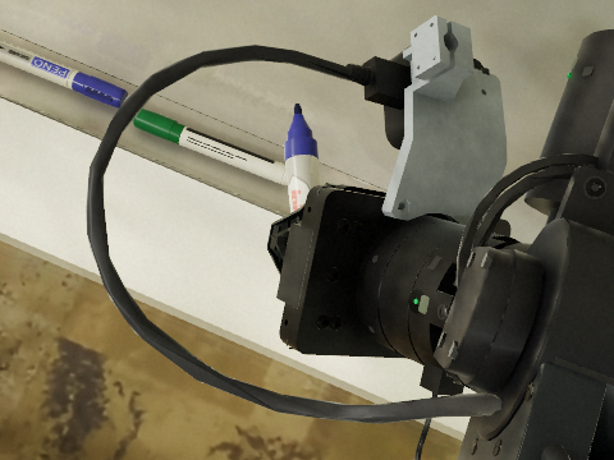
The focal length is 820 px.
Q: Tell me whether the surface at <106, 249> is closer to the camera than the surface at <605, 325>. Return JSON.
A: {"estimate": false}
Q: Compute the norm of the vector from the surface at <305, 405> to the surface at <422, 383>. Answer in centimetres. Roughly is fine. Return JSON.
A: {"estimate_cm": 7}
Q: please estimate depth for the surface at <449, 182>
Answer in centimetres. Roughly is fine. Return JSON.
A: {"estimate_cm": 33}
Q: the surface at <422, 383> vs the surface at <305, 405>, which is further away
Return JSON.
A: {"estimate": "surface at <422, 383>"}
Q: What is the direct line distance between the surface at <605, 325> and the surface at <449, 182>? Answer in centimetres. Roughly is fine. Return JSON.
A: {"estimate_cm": 16}
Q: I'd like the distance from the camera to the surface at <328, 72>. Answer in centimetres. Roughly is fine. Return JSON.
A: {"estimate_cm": 32}
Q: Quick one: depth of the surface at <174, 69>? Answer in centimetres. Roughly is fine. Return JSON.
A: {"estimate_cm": 27}
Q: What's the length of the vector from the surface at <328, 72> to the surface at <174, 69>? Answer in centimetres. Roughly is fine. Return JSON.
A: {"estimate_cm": 7}
